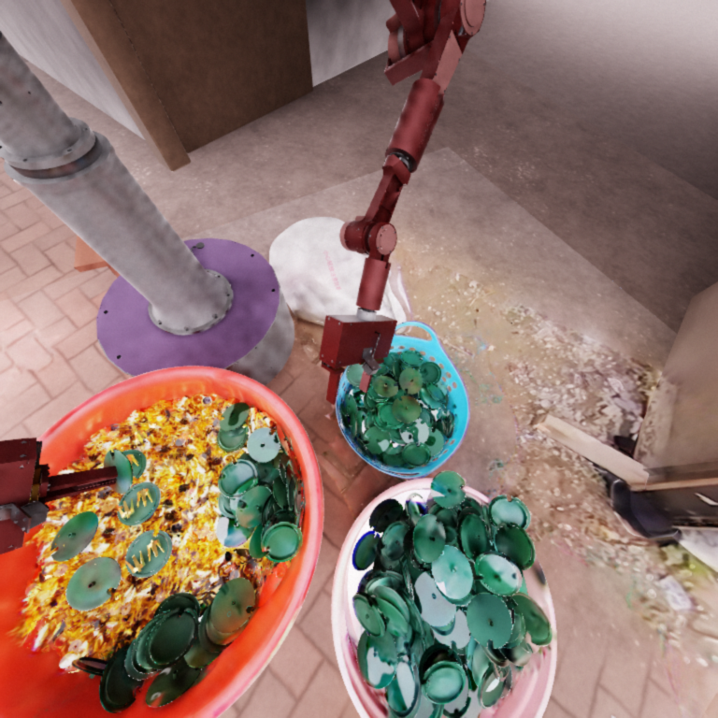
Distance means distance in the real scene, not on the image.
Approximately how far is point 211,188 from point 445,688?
2.160 meters

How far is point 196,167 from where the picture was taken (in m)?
1.574

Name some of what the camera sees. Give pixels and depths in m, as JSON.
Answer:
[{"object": "green disc", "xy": [482, 618], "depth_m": 0.441}, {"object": "pink plastic basket", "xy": [342, 624], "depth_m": 0.479}]

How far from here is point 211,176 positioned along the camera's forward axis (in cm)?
154.9

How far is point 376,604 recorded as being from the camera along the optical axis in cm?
47.6

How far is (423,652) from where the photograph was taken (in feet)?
1.495

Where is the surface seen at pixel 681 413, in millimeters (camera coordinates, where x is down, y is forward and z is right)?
(192, 887, 1130)

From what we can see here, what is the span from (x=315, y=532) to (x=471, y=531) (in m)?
0.306

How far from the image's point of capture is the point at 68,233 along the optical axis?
1.317 meters

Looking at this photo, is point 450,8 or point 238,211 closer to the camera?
point 450,8

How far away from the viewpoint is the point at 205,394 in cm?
64.1

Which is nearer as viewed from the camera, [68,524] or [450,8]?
[450,8]

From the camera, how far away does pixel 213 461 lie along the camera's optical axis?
1.880ft

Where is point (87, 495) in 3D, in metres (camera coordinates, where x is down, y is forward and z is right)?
(0.293, 0.540, -0.580)

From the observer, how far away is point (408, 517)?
57.3 cm

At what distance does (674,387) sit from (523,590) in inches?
42.23

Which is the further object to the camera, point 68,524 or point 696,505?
point 696,505

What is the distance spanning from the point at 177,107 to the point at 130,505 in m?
1.986
